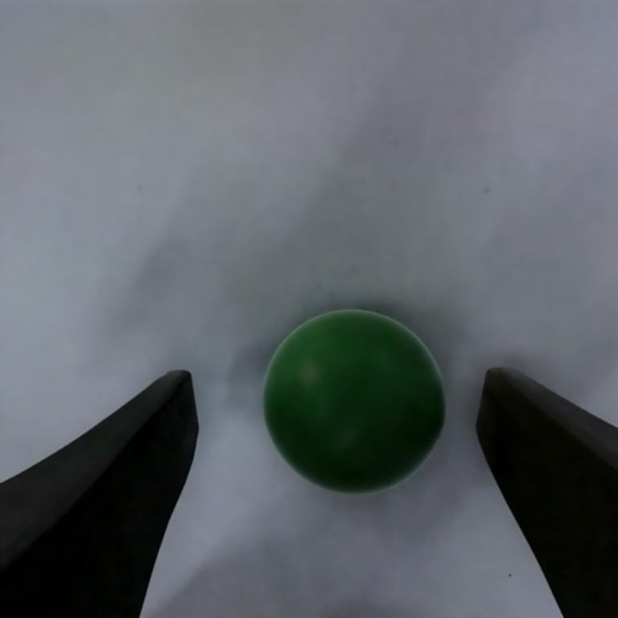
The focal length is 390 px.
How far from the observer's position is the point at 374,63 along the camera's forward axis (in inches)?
4.12

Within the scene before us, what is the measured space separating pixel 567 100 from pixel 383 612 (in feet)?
0.557

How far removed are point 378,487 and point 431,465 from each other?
2.00 inches

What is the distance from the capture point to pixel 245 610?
5.34 inches

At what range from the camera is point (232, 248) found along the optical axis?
4.48 inches

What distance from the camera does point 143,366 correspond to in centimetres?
12.0

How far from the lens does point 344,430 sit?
2.99 inches

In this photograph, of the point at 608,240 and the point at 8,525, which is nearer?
the point at 8,525

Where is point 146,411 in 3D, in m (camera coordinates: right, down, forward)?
(-0.033, 0.021, 0.078)

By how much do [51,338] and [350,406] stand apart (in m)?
0.097

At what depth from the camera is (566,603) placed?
0.072 m

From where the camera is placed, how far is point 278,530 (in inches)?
5.12

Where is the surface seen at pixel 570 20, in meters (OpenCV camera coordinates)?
(0.068, -0.075, 0.102)

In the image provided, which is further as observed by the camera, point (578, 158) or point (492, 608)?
point (492, 608)

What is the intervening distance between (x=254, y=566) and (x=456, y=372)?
0.094 m

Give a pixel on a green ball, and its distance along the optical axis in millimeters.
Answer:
[352,397], 76 millimeters

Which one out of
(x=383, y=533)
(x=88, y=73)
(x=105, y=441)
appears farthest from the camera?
(x=383, y=533)

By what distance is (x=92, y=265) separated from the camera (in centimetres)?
11.5
